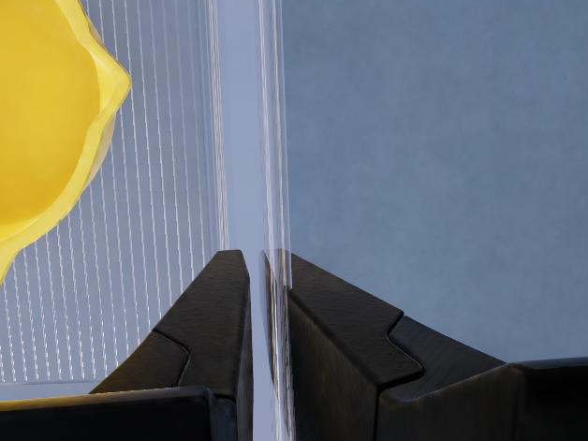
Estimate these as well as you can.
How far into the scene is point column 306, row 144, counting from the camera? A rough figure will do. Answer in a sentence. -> That's 9 inches.
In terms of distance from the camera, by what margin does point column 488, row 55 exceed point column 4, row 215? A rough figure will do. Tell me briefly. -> 2 inches farther.
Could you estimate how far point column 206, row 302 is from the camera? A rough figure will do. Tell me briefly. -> Roughly 3 inches from the viewpoint.
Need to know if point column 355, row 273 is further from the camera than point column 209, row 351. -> yes
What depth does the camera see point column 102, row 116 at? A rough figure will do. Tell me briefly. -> Around 5 inches.
